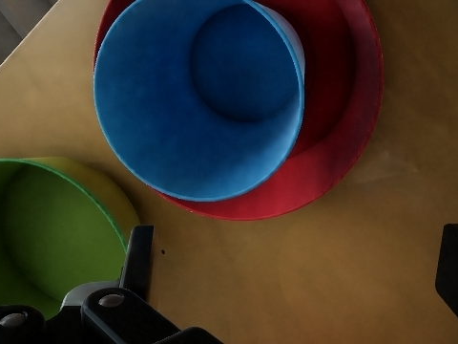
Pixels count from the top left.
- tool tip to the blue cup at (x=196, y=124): 10 cm
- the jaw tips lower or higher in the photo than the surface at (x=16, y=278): higher
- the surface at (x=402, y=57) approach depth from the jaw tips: 10 cm
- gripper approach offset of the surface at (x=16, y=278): 16 cm
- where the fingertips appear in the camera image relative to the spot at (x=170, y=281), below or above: above
